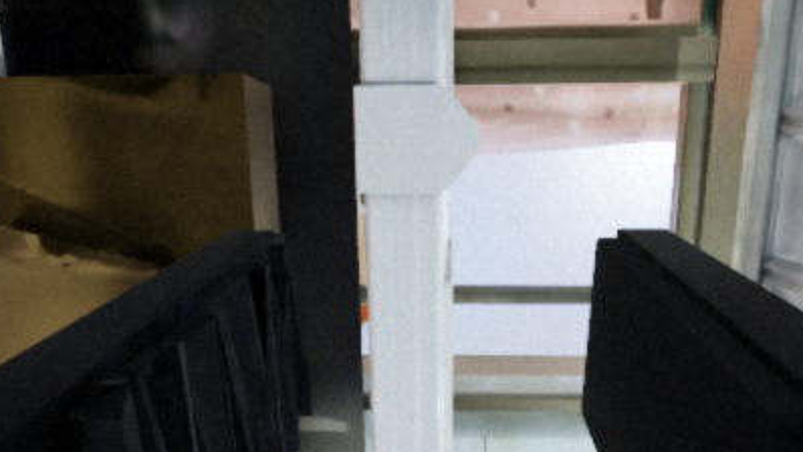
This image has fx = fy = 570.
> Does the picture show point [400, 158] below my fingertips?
No.
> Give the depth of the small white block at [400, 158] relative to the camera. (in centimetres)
33.2 centimetres.
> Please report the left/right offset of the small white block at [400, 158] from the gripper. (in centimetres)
Left by 2.9 centimetres.
